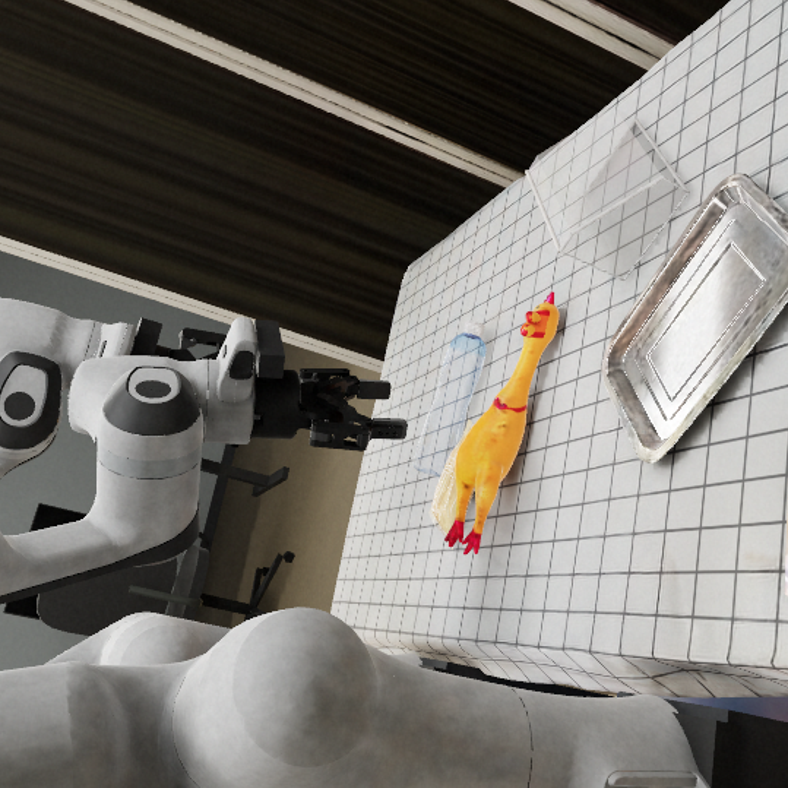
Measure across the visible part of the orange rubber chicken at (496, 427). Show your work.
Real size ≈ 34.2 cm
Edges: (449, 546), (551, 290)
Size in pixels = sqrt((551 - 449)^2 + (546 - 290)^2) = 276 px
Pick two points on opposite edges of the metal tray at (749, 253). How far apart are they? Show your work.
Real size ≈ 25.6 cm
Edges: (619, 419), (780, 206)
Size in pixels = sqrt((780 - 619)^2 + (419 - 206)^2) = 267 px
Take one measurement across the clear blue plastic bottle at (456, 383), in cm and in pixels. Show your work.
Real size ≈ 20.7 cm
Edges: (428, 474), (472, 334)
Size in pixels = sqrt((472 - 428)^2 + (474 - 334)^2) = 147 px
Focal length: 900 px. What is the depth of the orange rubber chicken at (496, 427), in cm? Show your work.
Distance from the camera = focal length * real size / size in pixels = 900 * 34.2 / 276 = 111.5 cm
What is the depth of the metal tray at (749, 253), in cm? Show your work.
Distance from the camera = focal length * real size / size in pixels = 900 * 25.6 / 267 = 86.3 cm
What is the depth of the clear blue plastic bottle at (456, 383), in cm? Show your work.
Distance from the camera = focal length * real size / size in pixels = 900 * 20.7 / 147 = 126.7 cm
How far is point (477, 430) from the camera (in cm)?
111.2
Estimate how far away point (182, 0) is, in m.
1.709
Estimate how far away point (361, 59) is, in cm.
176.7
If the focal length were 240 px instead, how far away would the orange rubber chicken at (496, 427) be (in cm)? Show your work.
Distance from the camera = focal length * real size / size in pixels = 240 * 34.2 / 276 = 29.7 cm
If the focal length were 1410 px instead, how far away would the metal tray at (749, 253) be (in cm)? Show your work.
Distance from the camera = focal length * real size / size in pixels = 1410 * 25.6 / 267 = 135.2 cm
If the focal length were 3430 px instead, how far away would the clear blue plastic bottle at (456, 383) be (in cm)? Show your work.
Distance from the camera = focal length * real size / size in pixels = 3430 * 20.7 / 147 = 483.0 cm
